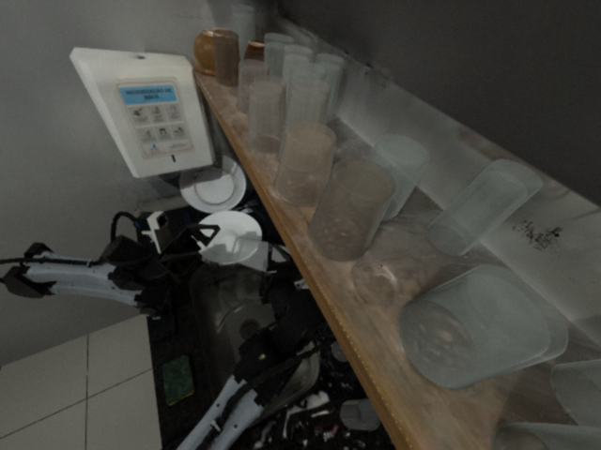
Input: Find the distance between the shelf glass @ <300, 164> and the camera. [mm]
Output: 319 mm
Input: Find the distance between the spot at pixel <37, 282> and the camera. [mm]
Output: 550 mm
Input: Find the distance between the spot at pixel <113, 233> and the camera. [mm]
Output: 499 mm
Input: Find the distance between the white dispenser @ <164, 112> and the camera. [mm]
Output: 661 mm
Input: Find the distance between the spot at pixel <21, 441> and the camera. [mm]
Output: 1135 mm
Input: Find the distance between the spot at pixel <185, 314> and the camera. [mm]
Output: 781 mm
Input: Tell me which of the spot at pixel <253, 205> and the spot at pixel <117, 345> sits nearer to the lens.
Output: the spot at pixel <253, 205>
